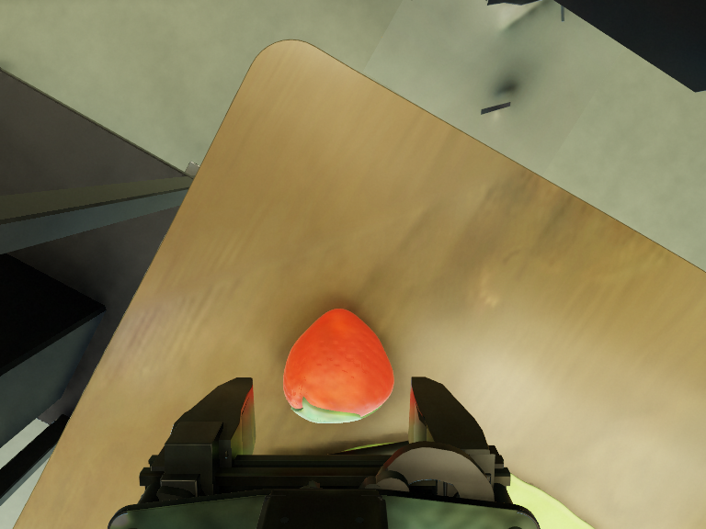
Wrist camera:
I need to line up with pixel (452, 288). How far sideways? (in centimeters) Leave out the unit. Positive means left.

-5.0

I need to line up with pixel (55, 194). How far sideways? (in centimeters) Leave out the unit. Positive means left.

22.1

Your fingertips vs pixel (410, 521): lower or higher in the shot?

higher

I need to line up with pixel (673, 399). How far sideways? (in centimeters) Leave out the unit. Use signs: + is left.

-15.1

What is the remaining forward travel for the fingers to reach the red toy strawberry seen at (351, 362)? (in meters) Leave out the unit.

0.021

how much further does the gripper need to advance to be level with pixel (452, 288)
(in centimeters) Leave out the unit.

5.2

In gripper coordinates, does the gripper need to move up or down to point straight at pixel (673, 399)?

down

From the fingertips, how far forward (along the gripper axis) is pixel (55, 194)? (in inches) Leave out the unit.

9.7

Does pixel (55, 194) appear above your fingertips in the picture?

yes

